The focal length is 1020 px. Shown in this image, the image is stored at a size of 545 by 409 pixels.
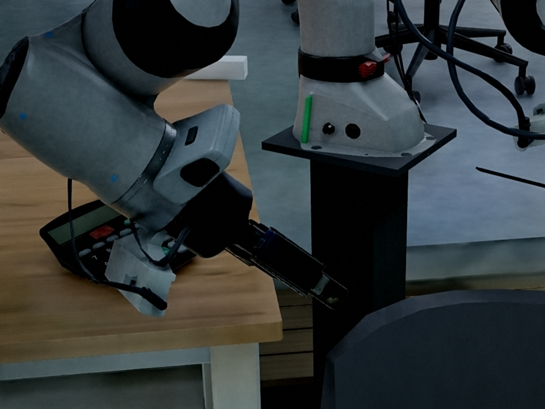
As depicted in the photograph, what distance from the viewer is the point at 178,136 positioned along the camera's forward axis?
851 mm

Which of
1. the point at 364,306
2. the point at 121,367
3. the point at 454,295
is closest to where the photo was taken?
the point at 454,295

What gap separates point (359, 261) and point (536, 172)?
128.9 cm

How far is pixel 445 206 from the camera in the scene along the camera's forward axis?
2518 mm

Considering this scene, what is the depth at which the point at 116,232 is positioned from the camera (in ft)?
3.981

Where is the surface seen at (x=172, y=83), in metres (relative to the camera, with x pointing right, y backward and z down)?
(-0.084, -0.855, -0.101)

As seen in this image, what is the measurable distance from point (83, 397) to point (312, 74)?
112.1cm

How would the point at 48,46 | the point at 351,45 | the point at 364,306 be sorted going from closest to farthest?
the point at 48,46, the point at 351,45, the point at 364,306

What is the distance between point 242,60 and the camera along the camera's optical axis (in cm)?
185.5

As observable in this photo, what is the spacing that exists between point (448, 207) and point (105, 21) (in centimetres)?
180.0

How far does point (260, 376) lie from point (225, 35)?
1257 mm

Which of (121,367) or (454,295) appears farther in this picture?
(121,367)

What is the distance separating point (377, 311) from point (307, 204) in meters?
1.609

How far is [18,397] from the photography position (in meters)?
2.295

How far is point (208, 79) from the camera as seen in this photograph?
73.62 inches

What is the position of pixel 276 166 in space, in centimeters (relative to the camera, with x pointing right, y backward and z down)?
(1.1, -280.0, -10.4)

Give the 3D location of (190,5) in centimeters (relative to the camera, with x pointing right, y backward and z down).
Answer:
(-6.2, -77.8, -15.2)

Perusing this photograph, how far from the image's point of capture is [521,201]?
253.7 cm

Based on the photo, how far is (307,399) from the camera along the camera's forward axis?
198.7 centimetres

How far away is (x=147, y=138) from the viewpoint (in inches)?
32.73

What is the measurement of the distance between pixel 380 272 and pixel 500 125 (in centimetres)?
80.8

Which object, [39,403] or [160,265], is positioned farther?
[39,403]

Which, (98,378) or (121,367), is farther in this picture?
(98,378)
